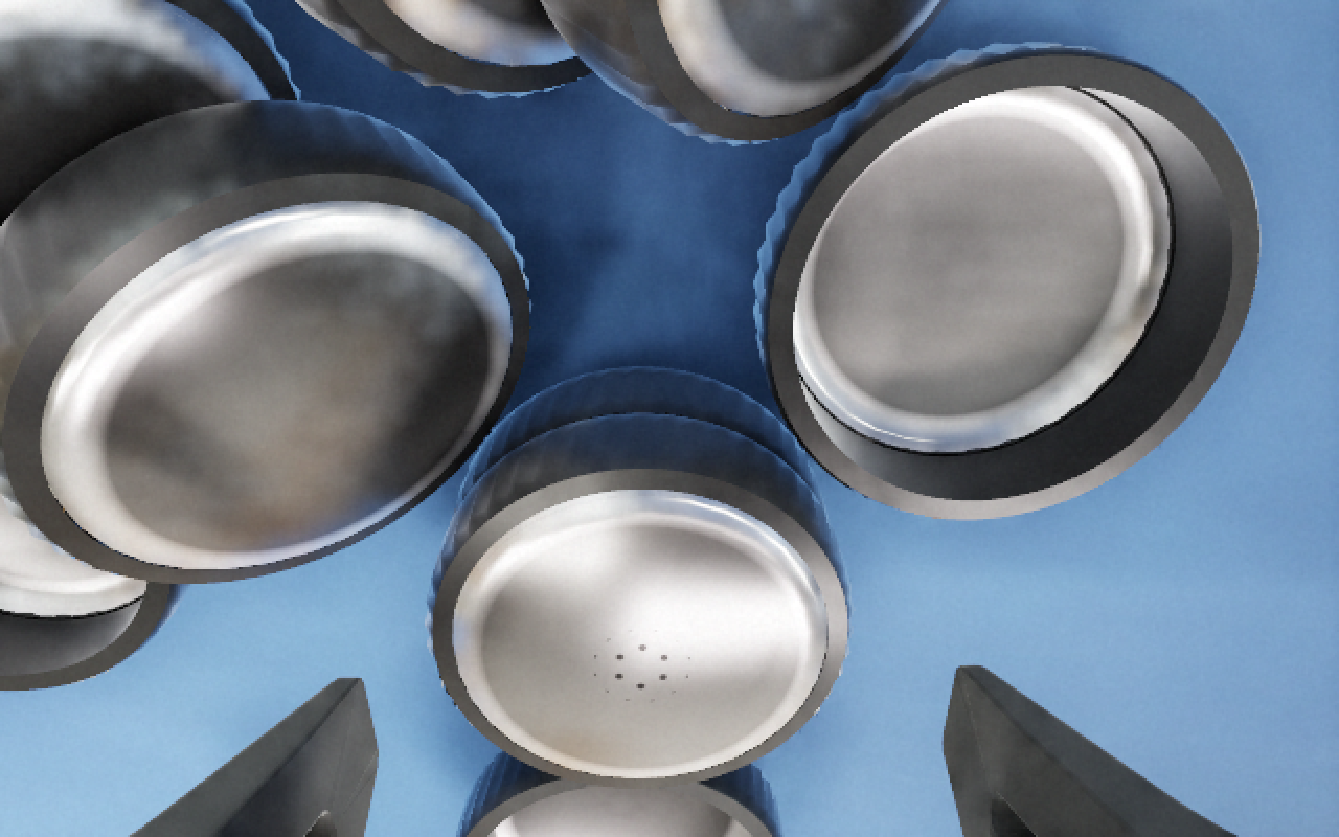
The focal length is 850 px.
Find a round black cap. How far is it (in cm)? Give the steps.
Pixel: (706, 630)
Endpoints: (431, 582), (851, 620)
Apparent size = sqrt((851 - 431)**2 + (620 - 582)**2) = 422 px
Real size ~ 5.4 cm
Depth = focal length * real size / apparent size = 850 * 5.4 / 422 = 10.9 cm
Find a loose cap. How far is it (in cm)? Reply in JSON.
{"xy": [325, 396], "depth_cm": 8.8}
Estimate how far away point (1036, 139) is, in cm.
10.4
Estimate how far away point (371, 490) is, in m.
0.10
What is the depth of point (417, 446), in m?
0.10
